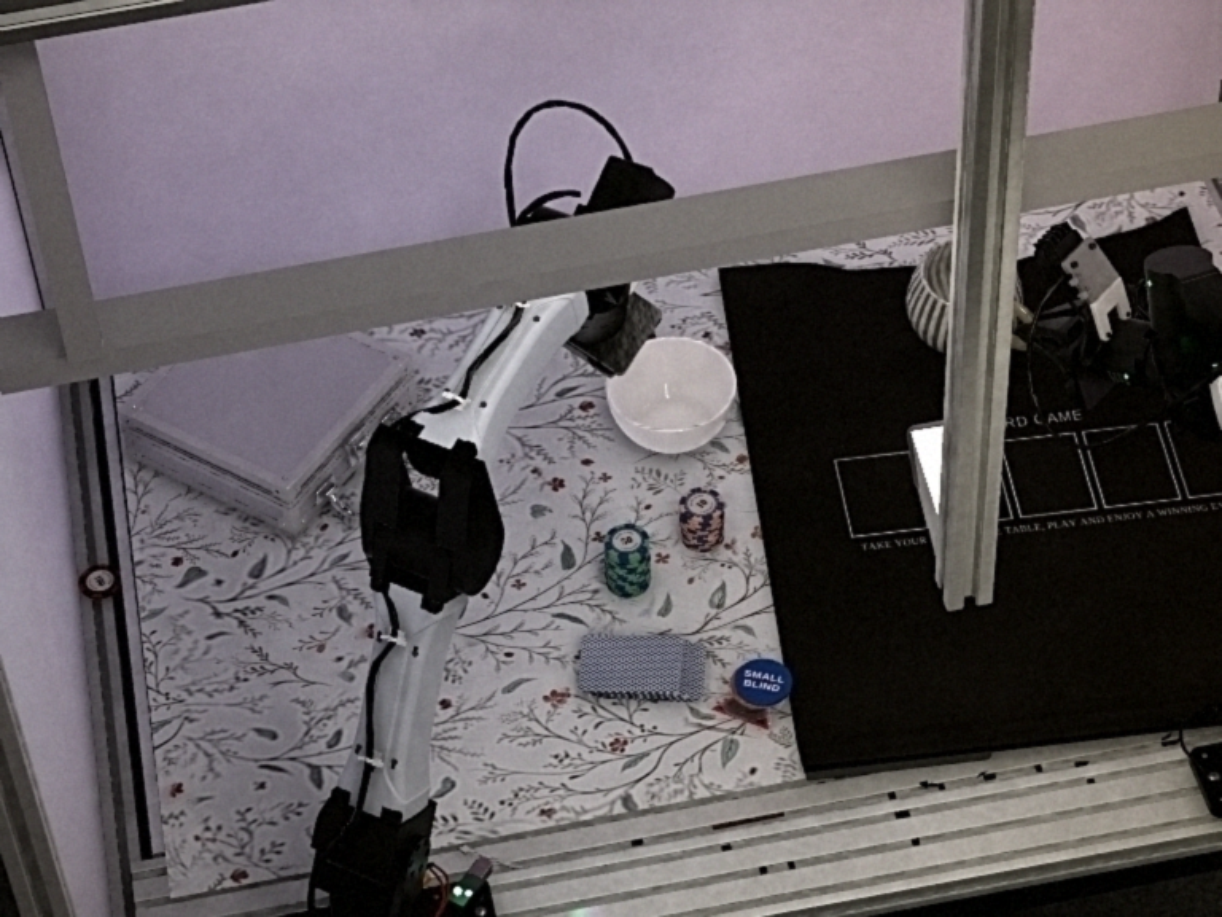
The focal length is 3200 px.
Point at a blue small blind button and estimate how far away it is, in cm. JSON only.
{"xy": [770, 686], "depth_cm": 275.3}
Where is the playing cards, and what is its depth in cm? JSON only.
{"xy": [640, 666], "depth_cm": 280.2}
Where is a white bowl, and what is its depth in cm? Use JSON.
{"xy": [665, 394], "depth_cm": 302.6}
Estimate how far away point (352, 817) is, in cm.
249.9
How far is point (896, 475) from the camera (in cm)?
295.0
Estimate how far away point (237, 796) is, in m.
2.740
